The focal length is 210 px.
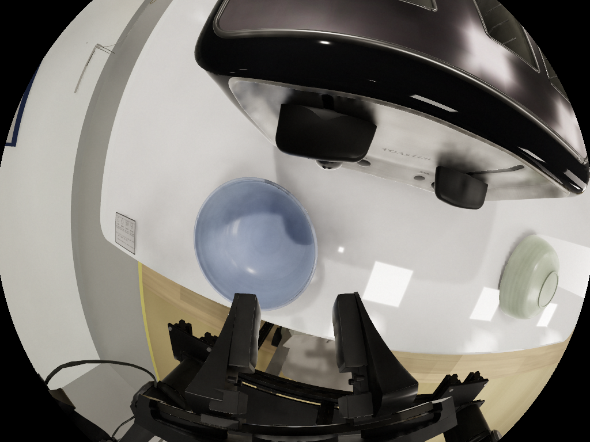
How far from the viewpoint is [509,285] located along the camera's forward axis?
158mm

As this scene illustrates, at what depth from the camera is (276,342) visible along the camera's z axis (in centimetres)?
100.1

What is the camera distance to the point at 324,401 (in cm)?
32.5

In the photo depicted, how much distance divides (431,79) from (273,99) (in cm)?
7.9

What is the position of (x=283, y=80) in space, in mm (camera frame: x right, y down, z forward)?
(-4, -51, 63)

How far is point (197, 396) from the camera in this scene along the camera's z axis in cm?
5.9

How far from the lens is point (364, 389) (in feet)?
0.22

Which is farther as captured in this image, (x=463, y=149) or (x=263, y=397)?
(x=263, y=397)

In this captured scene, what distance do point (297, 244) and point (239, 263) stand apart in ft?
0.25

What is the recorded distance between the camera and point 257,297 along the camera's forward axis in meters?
0.21

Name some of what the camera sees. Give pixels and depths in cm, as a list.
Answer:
- green bowl (513,286): 15.0 cm
- blue bowl (256,243): 24.3 cm

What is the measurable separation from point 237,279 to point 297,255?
77 millimetres

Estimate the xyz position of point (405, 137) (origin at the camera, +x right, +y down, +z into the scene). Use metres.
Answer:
(0.060, -0.045, 0.094)

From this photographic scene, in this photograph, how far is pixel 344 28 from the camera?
49 millimetres

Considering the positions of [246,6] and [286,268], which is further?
[286,268]

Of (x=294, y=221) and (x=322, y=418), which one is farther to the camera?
(x=322, y=418)

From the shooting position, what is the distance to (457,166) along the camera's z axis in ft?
0.37

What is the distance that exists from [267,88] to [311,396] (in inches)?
19.81
